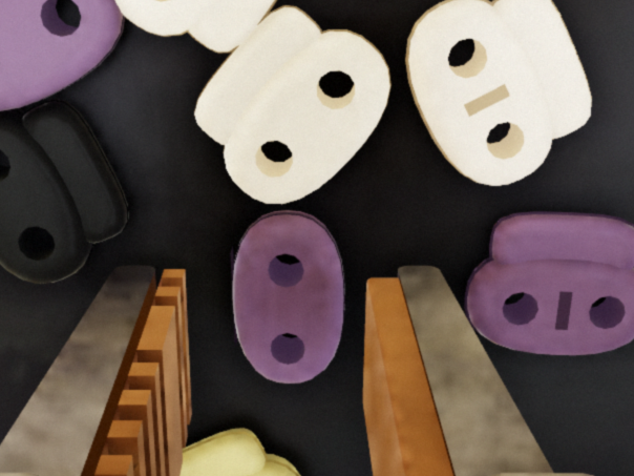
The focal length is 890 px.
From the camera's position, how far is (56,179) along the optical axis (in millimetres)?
90

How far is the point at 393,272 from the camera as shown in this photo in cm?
10.1

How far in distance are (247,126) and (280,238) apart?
0.012m

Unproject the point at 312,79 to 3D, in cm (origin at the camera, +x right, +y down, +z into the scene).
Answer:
(0.0, -1.5, 8.7)

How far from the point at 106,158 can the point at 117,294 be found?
19 mm

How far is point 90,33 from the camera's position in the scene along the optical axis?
8.4 cm

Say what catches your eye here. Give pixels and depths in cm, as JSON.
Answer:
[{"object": "black stopper", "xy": [61, 192], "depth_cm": 9.1}, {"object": "purple oval disc", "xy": [302, 293], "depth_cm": 9.4}, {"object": "white stopper", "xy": [524, 66], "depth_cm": 8.7}]

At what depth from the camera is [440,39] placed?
86mm

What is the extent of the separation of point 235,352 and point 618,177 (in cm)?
4.7

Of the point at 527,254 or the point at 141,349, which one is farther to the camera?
the point at 527,254

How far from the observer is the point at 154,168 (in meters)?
0.096

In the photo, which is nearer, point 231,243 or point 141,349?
point 141,349

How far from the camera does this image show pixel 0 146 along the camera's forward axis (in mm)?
88

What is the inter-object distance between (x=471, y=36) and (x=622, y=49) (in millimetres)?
18

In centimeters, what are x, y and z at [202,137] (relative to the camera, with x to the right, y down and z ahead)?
(-1.2, -1.1, 9.5)

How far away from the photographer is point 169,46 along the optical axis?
91 millimetres

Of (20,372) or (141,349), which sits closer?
(141,349)

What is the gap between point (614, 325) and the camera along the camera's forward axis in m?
0.097
